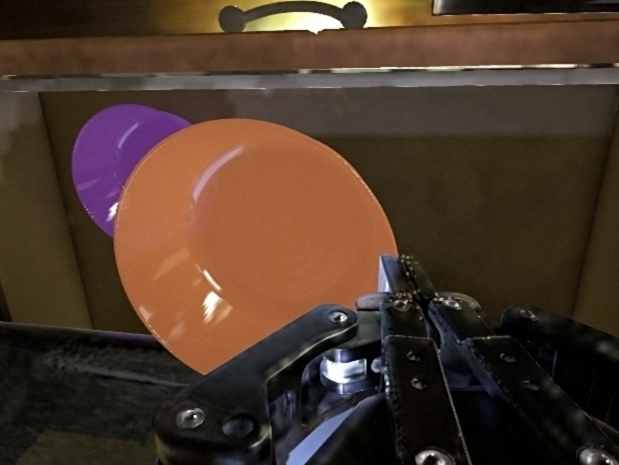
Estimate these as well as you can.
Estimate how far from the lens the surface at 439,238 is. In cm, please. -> Maybe 38.1 centimetres.
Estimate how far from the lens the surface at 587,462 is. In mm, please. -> Looks like 71 millimetres.
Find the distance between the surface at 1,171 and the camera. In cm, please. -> It's roughly 36.2 centimetres from the lens.
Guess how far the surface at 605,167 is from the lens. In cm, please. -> Its depth is about 33.8 centimetres.
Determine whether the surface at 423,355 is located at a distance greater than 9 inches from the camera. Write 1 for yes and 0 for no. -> 0
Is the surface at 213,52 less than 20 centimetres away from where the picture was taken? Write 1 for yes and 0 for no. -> 0
